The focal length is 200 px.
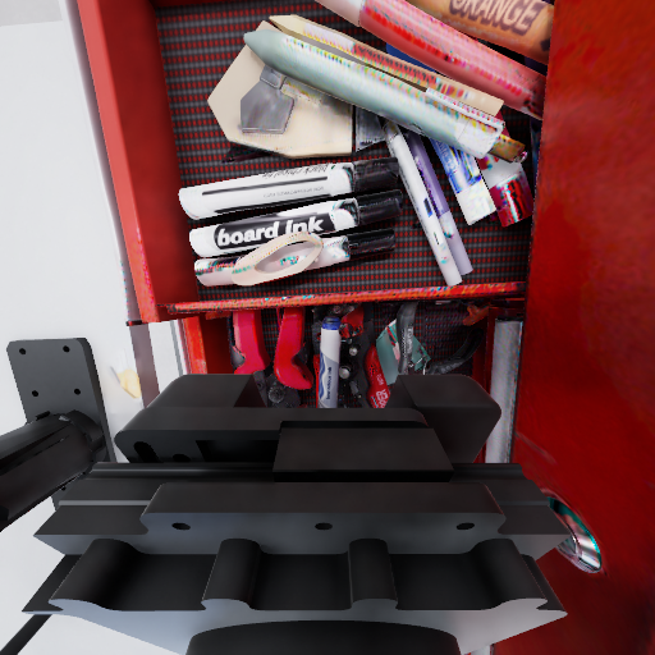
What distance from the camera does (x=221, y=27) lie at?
0.342 feet

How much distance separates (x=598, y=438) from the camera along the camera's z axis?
69 mm

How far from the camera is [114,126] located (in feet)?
0.27

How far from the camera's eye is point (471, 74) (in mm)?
88

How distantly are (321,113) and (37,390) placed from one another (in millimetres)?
322

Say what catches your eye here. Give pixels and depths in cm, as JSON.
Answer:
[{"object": "pinkish red marker", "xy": [491, 77], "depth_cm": 8.6}, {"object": "beige slab", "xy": [306, 126], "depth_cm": 10.7}, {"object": "light green marker", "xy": [384, 99], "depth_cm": 9.0}]

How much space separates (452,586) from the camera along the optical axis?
31 mm

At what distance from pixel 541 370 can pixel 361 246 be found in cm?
9.8

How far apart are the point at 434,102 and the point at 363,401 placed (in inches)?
6.97

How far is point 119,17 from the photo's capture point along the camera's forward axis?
0.281 feet

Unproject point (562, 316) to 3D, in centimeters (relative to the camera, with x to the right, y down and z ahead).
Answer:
(9.1, -0.4, 7.8)

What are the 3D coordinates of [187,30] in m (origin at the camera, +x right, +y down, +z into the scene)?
(-0.073, -0.154, 0.105)

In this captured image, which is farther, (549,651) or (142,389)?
(142,389)

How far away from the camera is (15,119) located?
15.6 cm

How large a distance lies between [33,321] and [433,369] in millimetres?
354

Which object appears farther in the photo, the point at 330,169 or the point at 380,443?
the point at 330,169

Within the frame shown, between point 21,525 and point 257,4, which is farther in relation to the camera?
point 21,525

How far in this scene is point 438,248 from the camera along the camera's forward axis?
11.2 centimetres
